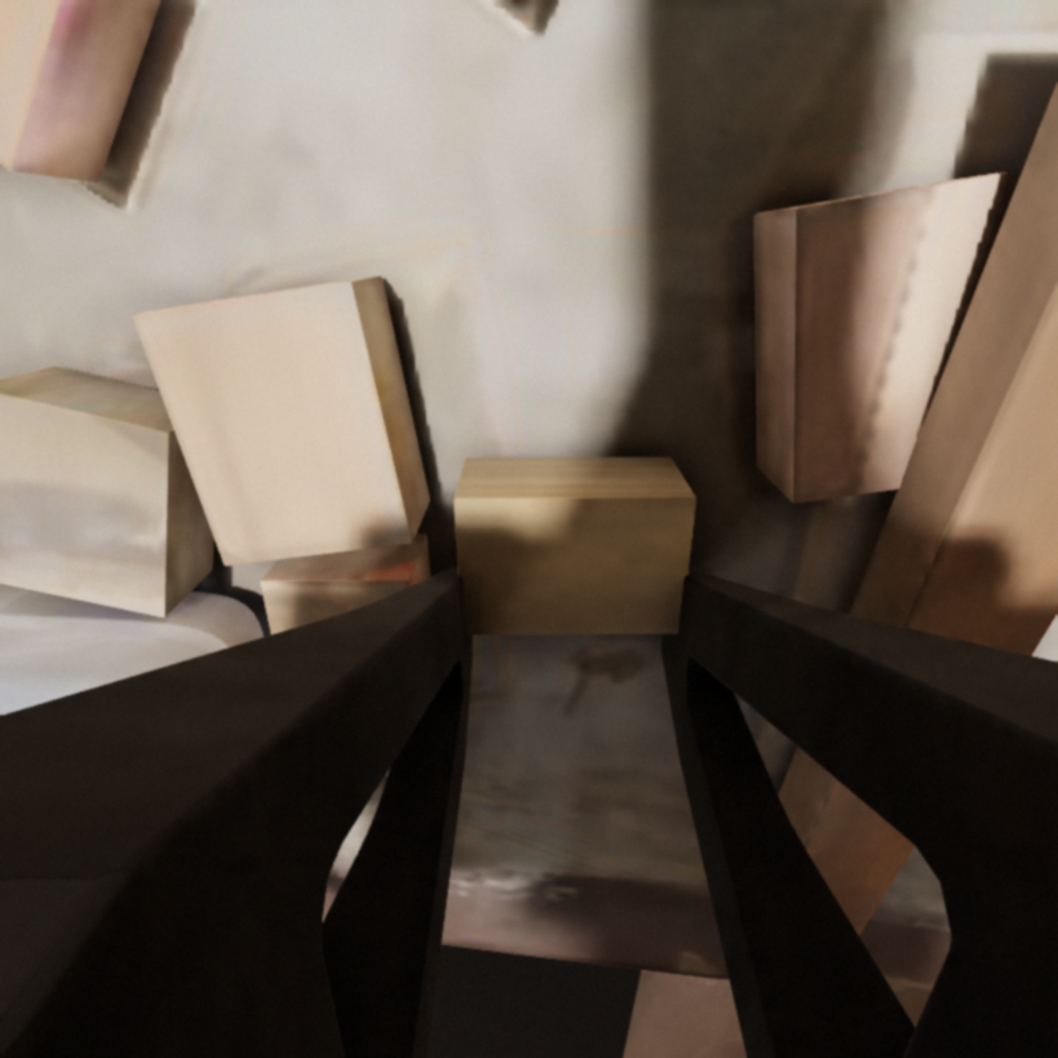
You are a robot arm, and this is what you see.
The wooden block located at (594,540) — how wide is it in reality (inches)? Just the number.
1.2
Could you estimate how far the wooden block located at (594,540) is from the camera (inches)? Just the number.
3.2
